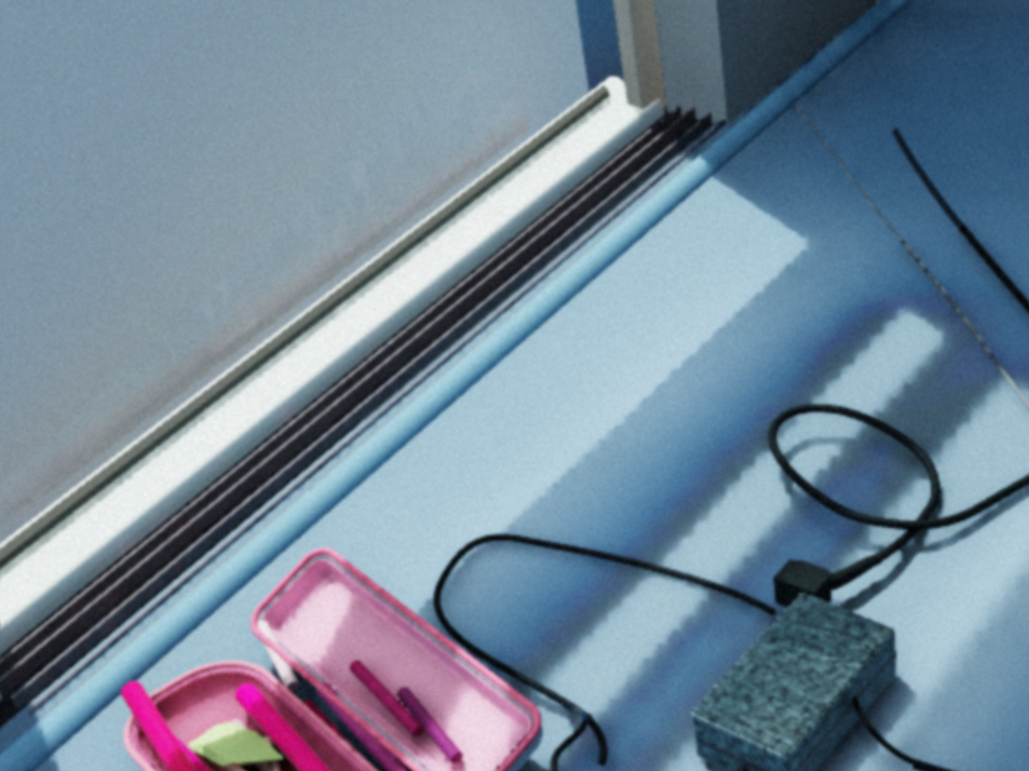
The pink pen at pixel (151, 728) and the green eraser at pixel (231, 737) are 47 mm apart.
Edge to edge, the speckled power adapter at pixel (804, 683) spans 75 mm.
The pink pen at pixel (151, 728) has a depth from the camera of 1051 mm.
